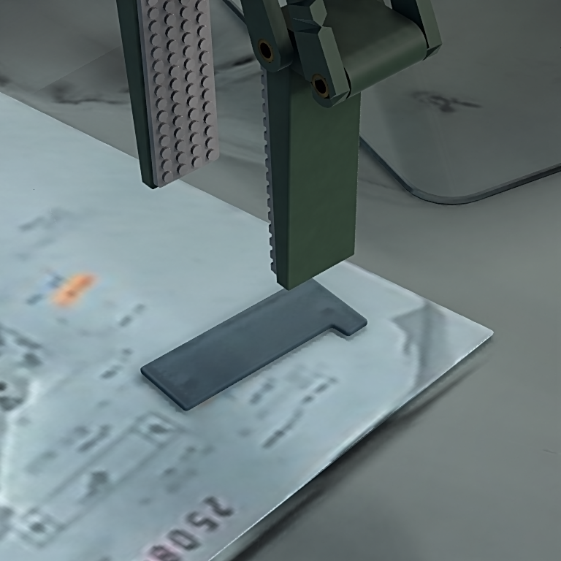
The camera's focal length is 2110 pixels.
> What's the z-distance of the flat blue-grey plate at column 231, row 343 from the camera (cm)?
Approx. 62.4 cm.
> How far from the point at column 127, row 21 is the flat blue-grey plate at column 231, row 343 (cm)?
Approx. 11.3 cm.
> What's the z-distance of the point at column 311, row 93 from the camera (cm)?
Approx. 51.3 cm.
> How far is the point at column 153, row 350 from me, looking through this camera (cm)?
Approx. 62.7 cm.
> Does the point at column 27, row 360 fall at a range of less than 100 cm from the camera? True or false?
True.
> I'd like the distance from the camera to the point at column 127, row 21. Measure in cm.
Approx. 55.6 cm.
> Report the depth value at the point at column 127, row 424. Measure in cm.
Approx. 60.3 cm.
